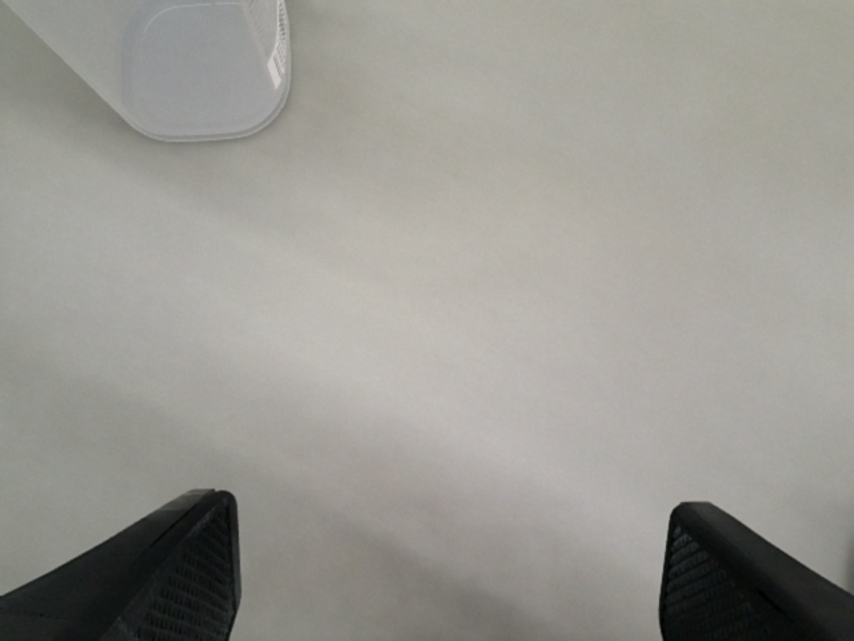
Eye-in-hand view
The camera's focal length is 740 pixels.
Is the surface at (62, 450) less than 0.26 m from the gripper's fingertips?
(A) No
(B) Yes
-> (B)
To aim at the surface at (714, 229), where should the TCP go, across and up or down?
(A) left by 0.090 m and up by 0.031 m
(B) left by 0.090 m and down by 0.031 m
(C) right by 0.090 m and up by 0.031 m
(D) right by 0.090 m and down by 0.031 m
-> (C)
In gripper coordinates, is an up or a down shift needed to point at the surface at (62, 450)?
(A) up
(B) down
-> (B)
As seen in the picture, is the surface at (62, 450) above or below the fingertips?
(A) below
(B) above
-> (B)
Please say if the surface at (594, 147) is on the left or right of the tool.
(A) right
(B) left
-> (A)
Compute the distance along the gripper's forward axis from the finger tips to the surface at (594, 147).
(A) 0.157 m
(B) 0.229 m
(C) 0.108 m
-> (A)
